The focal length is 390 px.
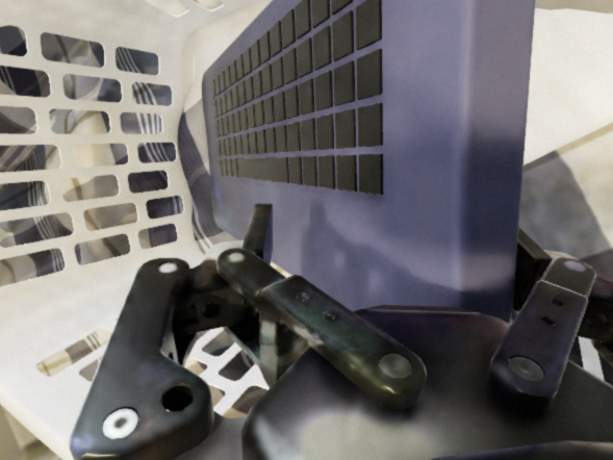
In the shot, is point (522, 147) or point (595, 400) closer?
point (595, 400)

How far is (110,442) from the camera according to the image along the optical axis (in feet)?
0.208

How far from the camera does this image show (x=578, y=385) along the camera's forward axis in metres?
0.081

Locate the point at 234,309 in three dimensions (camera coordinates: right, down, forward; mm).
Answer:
(-21, 24, 115)

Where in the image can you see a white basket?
(8,364)

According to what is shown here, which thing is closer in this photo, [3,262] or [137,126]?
[137,126]

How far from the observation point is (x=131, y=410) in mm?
69

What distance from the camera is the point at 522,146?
0.398 feet

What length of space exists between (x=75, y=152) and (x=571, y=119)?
1.888ft

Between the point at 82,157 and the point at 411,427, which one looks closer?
the point at 411,427

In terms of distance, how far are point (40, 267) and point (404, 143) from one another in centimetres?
71.9

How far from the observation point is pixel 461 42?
11.1cm

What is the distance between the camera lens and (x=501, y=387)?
75 millimetres

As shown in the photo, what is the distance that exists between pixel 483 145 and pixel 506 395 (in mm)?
73

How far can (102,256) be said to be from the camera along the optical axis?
22.07 inches

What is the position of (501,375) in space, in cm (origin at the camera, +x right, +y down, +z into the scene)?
(3.7, 2.8, 7.5)

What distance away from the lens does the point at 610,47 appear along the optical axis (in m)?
0.267

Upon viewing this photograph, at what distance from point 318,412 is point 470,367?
0.115 feet
